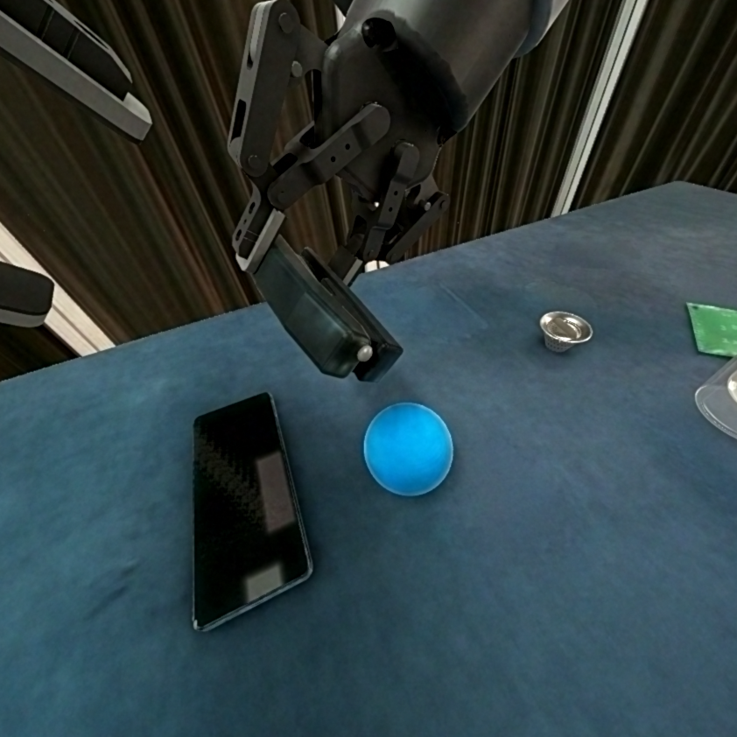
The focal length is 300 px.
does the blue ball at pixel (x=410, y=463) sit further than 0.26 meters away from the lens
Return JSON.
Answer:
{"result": false}
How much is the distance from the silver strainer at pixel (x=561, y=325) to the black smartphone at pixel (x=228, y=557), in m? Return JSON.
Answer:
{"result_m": 0.345}
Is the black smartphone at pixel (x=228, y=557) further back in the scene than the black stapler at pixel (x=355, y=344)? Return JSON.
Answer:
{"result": true}
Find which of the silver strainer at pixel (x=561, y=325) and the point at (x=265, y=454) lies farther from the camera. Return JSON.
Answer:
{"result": "silver strainer at pixel (x=561, y=325)"}
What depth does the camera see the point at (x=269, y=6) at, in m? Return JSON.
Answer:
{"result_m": 0.099}
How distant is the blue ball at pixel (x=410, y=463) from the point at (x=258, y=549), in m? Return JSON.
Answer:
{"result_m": 0.117}
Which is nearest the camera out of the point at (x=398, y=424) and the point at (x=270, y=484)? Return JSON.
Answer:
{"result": "point at (x=398, y=424)"}
